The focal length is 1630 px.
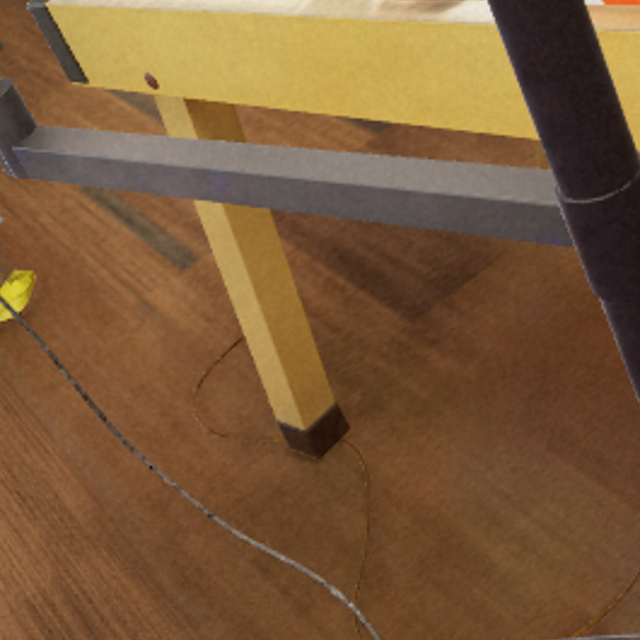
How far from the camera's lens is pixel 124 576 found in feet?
8.211

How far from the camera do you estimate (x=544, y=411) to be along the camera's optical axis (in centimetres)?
240.4

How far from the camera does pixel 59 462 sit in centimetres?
283.4

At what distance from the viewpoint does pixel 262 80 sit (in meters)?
2.077

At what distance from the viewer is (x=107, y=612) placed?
96.42 inches

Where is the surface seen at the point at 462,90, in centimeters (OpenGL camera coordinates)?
(15.4, 24.8, -180.1)

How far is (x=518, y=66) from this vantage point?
562mm

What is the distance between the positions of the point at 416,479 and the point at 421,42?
809 millimetres

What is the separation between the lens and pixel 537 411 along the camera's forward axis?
7.908ft

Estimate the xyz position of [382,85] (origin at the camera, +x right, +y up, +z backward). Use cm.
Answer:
(7.1, 26.8, -189.9)

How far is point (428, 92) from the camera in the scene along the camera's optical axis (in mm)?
1847

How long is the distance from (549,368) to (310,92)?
2.235ft

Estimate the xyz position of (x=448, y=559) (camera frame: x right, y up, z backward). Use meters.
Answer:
(0.175, -0.328, -2.238)

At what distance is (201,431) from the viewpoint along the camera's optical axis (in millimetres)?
2729
